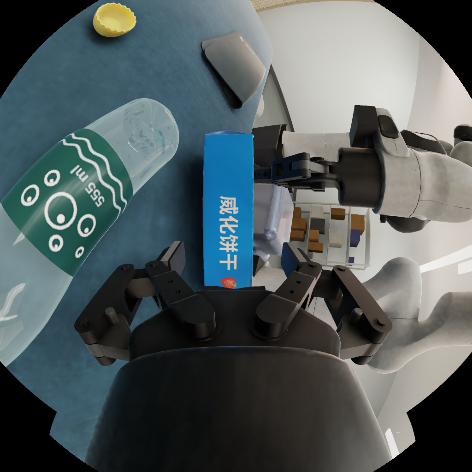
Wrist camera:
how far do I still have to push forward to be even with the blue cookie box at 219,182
About 3.6cm.
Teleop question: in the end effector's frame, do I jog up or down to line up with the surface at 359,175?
Up.
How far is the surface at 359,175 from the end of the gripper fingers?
About 15.2cm.
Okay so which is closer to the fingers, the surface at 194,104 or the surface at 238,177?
The surface at 238,177.
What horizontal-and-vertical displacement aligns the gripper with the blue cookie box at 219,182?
1.3cm to the left, 5.3cm up.
